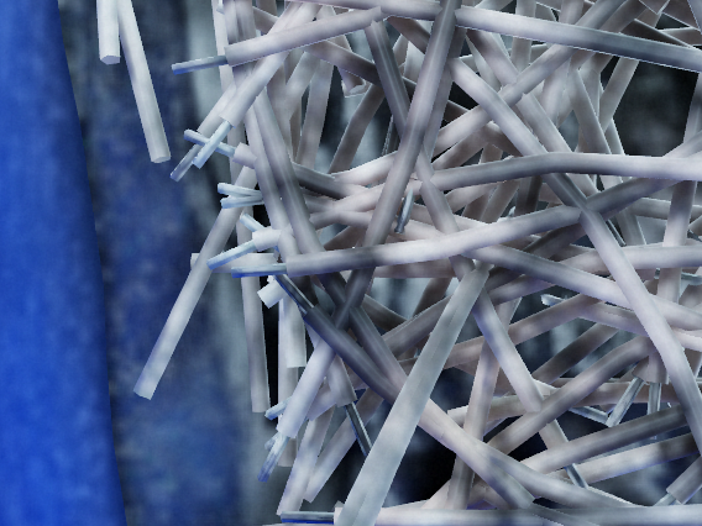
From the viewpoint of this shot, is pixel [11, 503] under 6 cm away?

Nope.

I want to know how far pixel [299, 91] is from the camera.

9.1 cm.

Estimate the distance from the camera to pixel [163, 192].

10.3 cm.

At what distance from the camera does pixel [422, 189] appear?

8.3 cm.

I'm wondering how far pixel [163, 192] is from pixel [507, 236].

3.7 cm.

Find the depth of pixel [507, 236].

8.1 cm.

What distance is pixel [62, 120] from the camera at?

10.2 cm.

